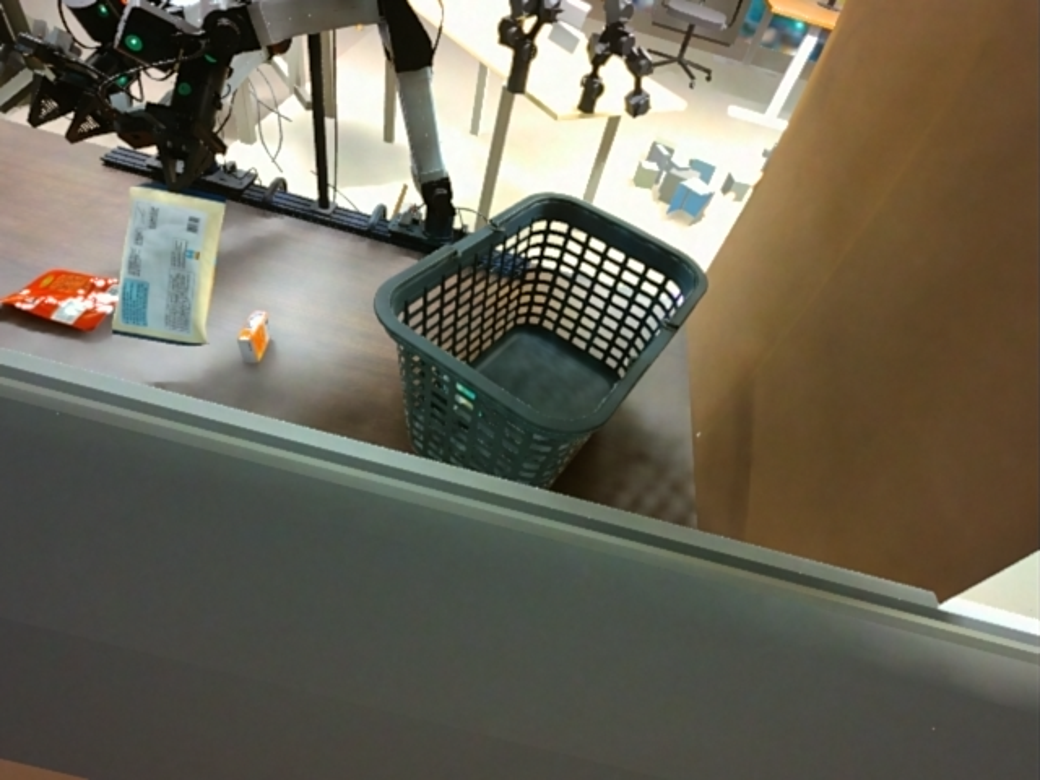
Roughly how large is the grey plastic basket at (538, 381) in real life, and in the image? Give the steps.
Physical size ≈ 46.2 cm
Opposite edges: (417, 453), (604, 211)
Size in pixels = √((604 - 417)² + (453 - 211)²) = 306 px
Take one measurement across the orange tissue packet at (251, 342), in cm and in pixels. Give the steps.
Physical size ≈ 8.1 cm
Opposite edges: (243, 358), (266, 313)
Size in pixels = √((266 - 243)² + (358 - 313)²) = 51 px
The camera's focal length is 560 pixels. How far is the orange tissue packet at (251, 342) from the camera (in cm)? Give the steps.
Depth = focal length · physical size / size in pixels = 560 · 8.1 / 51 = 88.9 cm
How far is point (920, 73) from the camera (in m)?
0.591
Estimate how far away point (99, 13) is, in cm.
82.2
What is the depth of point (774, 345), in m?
0.782
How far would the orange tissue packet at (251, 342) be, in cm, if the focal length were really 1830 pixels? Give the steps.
Depth = focal length · physical size / size in pixels = 1830 · 8.1 / 51 = 290.6 cm
